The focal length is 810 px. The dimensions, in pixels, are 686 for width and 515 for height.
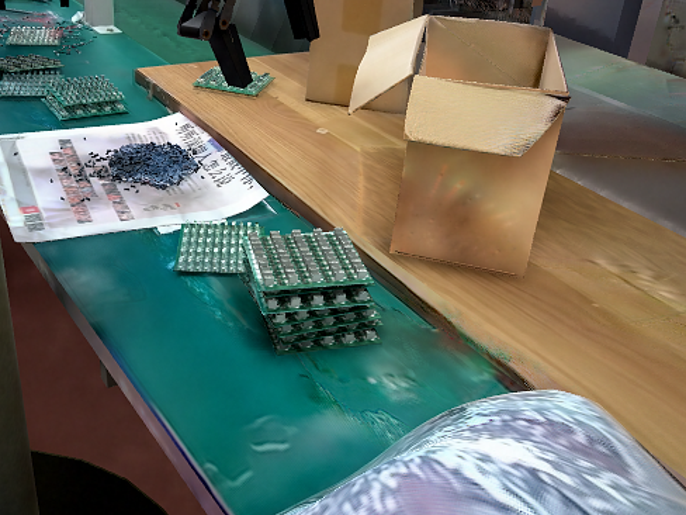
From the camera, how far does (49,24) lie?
1.37 meters

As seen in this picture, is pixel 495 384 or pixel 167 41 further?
pixel 167 41

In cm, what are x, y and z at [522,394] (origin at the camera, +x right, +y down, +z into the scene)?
(12.2, 9.3, 54.9)

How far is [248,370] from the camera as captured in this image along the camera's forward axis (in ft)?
2.01

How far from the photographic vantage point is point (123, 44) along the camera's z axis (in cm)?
131.2

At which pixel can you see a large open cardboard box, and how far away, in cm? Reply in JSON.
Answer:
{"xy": [446, 199], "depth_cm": 70.0}

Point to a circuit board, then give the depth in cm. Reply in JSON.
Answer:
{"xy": [27, 64], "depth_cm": 112.9}

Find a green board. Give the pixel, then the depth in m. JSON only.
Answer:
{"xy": [69, 110], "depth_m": 1.028}

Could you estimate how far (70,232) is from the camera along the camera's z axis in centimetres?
76.6

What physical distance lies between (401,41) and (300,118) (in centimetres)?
26.1

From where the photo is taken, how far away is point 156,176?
88.1 centimetres

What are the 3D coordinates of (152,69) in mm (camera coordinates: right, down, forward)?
(-268, -264, 1135)

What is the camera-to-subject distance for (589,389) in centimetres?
59.1

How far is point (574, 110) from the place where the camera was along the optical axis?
45.56 inches

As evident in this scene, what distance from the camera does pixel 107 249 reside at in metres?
0.75

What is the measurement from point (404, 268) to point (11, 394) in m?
0.36

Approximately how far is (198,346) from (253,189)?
0.845 feet

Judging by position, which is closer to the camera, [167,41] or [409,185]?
[409,185]

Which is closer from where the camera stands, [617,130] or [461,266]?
[461,266]

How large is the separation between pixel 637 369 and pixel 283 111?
58.2cm

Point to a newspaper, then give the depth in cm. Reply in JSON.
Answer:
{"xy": [40, 163], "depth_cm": 89.1}
